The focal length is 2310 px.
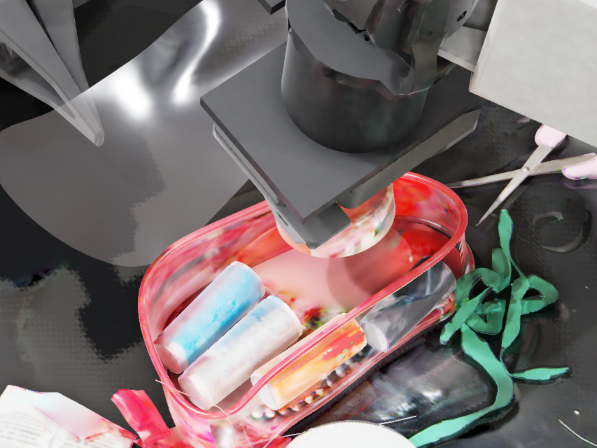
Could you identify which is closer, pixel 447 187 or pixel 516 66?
pixel 516 66

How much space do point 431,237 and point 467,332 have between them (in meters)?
0.06

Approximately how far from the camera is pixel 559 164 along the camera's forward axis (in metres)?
1.07

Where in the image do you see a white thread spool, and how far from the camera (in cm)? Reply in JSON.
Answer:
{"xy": [239, 348], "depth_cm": 99.5}

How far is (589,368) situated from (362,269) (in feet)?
0.37

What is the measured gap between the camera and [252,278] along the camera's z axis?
102.8cm

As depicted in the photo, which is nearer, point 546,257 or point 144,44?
point 546,257

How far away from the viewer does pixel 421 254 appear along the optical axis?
1.04 meters

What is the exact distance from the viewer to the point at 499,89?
0.81 meters

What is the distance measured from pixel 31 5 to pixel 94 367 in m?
0.17

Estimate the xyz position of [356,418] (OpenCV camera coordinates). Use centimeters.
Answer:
(2.5, 8.4, 100.3)

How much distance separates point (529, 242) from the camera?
105.2 centimetres

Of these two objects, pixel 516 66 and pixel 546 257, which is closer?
pixel 516 66

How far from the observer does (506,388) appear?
3.275 feet

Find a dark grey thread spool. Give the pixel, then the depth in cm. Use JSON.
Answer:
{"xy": [397, 321], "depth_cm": 100.3}

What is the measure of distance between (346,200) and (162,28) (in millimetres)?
285

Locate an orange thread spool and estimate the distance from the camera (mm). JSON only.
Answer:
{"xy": [346, 340], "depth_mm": 995}

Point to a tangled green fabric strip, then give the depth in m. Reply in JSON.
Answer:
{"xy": [481, 351], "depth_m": 1.013}

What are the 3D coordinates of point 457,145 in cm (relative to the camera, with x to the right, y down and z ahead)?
(7.5, -3.7, 109.4)

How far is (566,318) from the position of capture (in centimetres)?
102.3

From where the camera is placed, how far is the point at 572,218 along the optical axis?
1.06 metres
